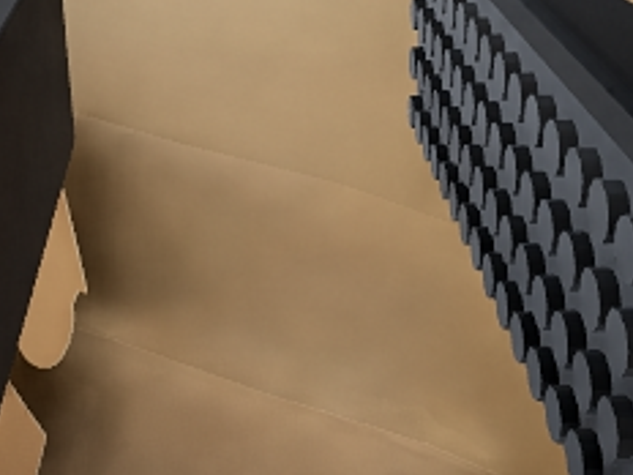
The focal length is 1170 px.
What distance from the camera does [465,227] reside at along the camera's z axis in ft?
0.289

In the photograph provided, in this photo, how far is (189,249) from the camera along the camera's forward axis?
0.211 meters

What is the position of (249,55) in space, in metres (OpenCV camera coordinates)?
(-0.011, -0.030, 0.192)

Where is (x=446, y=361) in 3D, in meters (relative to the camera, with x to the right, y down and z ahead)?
(0.023, 0.022, 0.216)

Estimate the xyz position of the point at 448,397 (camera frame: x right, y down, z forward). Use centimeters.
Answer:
(2.4, 2.9, 21.8)

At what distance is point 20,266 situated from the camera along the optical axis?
80 millimetres

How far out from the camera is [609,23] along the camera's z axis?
0.237ft

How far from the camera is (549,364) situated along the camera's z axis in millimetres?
69

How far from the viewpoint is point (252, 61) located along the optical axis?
0.630 ft

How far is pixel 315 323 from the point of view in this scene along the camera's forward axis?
216 mm

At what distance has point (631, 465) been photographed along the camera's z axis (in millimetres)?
58

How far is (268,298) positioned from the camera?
0.215m
